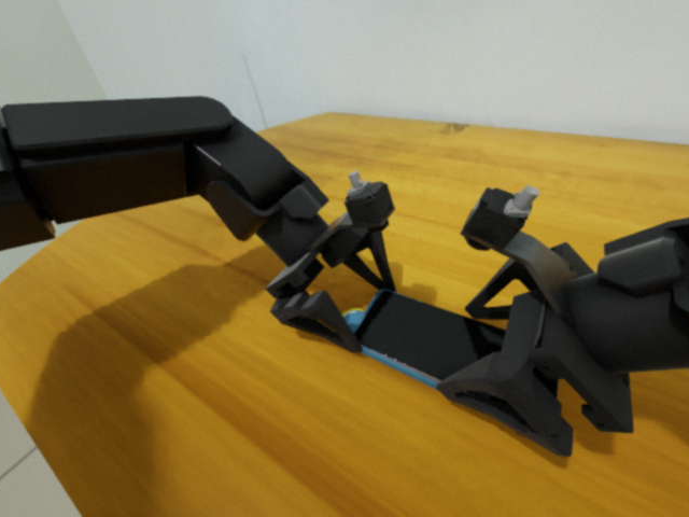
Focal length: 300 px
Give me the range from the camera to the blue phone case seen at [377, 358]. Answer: 281 mm.
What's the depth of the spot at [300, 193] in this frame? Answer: 265 mm.
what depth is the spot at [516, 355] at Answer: 179 mm.
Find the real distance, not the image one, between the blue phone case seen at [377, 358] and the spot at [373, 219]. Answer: 134 mm.
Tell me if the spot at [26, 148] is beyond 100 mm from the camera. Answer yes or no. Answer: Yes.
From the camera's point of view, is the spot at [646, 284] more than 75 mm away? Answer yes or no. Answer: Yes.
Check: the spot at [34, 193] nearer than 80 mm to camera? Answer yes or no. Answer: No.
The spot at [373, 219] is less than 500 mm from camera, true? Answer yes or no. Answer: Yes.
